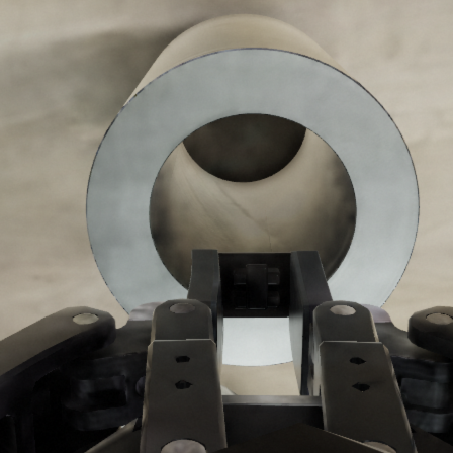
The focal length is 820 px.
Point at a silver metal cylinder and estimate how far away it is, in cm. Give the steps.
Location: (355, 168)
Edge pixels: (91, 167), (411, 158)
Size in the image = √((411 - 91)² + (167 - 158)²) = 320 px
True size ≈ 9.5 cm
Depth = focal length · true size / size in the image = 820 · 9.5 / 320 = 24.3 cm
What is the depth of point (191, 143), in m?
0.399
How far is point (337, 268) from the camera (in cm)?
25.2
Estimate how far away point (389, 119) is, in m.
0.240
